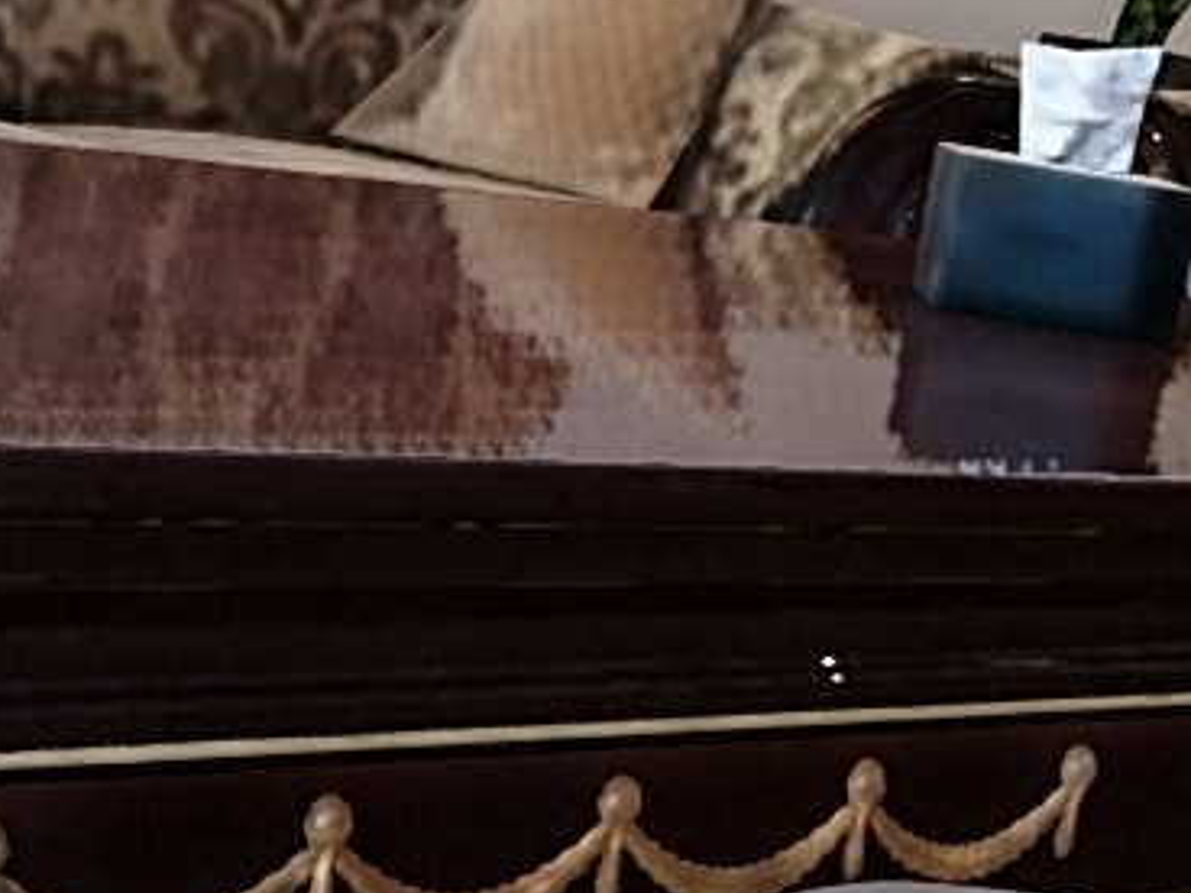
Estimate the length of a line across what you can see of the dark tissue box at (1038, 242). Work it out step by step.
Actual size ≈ 16.7 cm
Edges: (922, 223), (1187, 267)
Size in the image = √((1187 - 922)² + (267 - 223)²) = 269 px
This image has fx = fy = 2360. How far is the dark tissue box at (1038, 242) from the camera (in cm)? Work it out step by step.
Depth = focal length × actual size / size in the image = 2360 × 16.7 / 269 = 146.5 cm
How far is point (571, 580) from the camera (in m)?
0.767
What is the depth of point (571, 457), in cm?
74.4
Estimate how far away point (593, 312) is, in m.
1.098
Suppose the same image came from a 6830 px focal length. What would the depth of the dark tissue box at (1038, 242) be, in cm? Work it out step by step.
Depth = focal length × actual size / size in the image = 6830 × 16.7 / 269 = 424.0 cm
